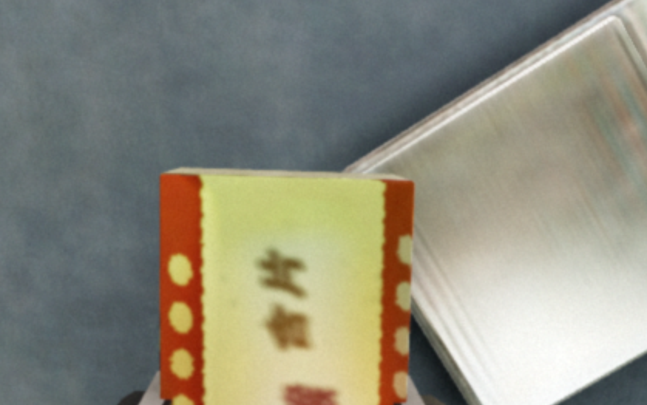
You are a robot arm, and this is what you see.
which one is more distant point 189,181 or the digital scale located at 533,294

The digital scale located at 533,294.

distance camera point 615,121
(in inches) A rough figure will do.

8 in.

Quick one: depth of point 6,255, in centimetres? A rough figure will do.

20 cm.

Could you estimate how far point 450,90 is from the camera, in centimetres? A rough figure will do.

21 cm.

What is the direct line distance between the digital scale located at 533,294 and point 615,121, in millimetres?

58 mm.

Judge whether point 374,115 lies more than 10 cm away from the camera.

Yes.

